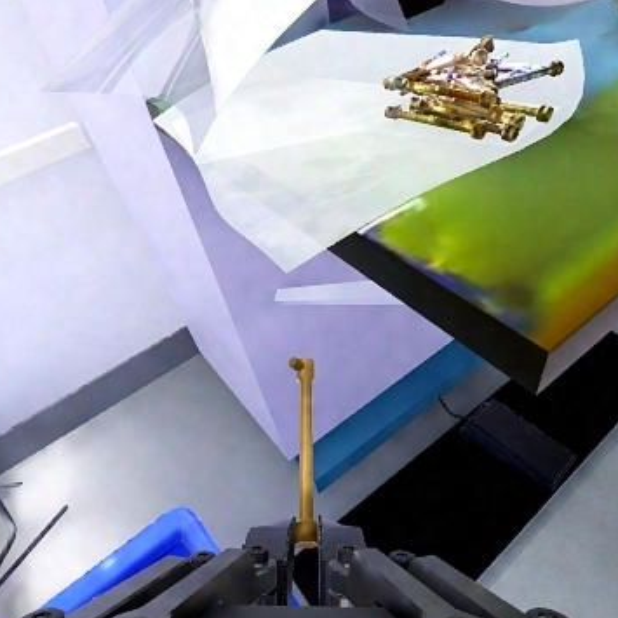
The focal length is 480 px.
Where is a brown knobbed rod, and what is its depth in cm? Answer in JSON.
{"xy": [305, 535], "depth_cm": 17.4}
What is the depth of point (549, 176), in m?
0.29
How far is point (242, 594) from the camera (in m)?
0.11
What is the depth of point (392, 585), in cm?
9.2
